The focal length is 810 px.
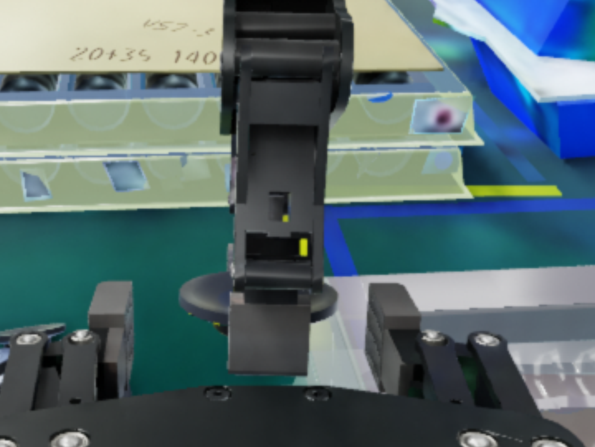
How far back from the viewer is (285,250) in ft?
0.58

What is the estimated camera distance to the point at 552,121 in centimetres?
61.9

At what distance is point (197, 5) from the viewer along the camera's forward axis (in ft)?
2.14

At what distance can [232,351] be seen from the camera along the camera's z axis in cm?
18.2

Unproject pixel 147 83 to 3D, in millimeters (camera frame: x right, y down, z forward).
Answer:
(-103, -96, 550)

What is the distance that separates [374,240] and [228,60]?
38.3cm

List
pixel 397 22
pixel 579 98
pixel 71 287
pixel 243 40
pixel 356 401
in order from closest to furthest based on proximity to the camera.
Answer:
pixel 356 401, pixel 243 40, pixel 71 287, pixel 579 98, pixel 397 22

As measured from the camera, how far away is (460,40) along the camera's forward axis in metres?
0.87

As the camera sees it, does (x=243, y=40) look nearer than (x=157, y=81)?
Yes

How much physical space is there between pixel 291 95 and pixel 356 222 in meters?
0.39

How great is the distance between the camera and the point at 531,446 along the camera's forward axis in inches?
4.87

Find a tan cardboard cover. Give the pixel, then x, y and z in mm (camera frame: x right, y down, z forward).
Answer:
(32, 32), at (-195, -141, 582)

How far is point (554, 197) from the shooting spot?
590 millimetres

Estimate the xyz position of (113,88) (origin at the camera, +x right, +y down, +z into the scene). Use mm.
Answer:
(-123, -90, 532)

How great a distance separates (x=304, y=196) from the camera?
0.16m

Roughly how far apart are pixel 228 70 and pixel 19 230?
0.40m

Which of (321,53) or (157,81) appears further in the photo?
(157,81)

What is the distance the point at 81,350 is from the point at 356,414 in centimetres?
5.5
